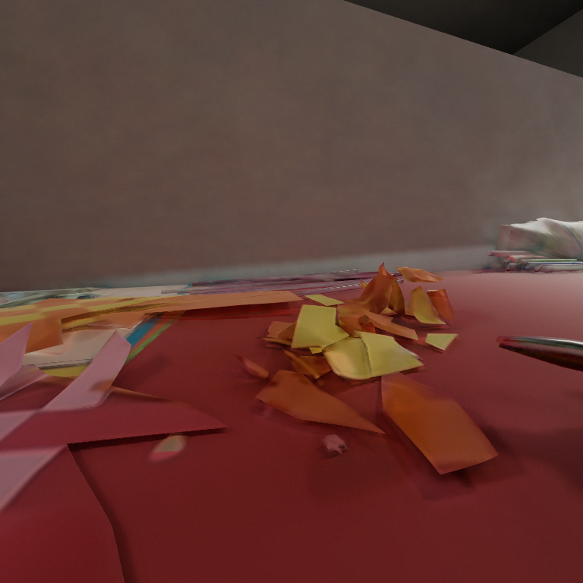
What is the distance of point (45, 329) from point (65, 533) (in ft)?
0.416

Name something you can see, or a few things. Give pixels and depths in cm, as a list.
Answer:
- orange paper scrap (460, 441): 5.4 cm

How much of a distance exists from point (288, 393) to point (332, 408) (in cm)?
1.5

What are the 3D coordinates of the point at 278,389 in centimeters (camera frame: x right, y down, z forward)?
(-0.4, 3.2, 7.7)

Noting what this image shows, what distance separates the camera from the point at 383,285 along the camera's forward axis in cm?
15.4

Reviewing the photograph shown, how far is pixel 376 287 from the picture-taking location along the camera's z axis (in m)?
0.157

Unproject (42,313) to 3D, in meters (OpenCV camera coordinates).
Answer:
(-0.153, 0.013, 0.146)

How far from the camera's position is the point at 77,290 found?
0.252 metres

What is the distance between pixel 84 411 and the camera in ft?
0.231

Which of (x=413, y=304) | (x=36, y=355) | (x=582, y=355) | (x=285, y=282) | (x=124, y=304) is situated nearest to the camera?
(x=582, y=355)

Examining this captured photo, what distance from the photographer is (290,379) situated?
0.082 meters

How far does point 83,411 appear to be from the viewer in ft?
0.230

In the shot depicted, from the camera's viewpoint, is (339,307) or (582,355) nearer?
(582,355)

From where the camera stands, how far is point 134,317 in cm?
15.3

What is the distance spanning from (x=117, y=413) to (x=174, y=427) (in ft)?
0.066

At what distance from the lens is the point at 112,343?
100 millimetres

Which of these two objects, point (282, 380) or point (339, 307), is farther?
point (339, 307)

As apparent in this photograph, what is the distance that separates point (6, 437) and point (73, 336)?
80 millimetres
